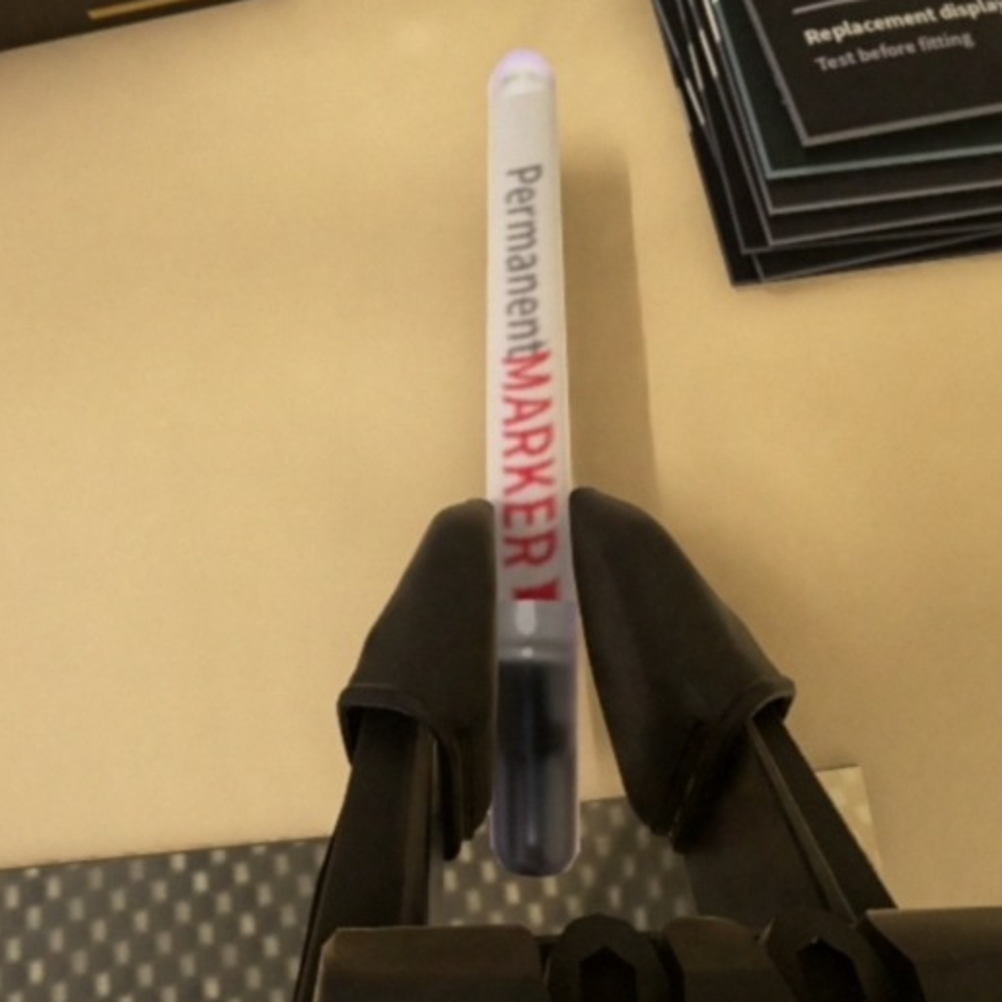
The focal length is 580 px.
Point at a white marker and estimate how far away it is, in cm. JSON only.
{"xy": [516, 261], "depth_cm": 10.9}
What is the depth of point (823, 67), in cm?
11.7
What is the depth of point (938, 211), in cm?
13.4
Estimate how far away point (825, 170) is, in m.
0.124
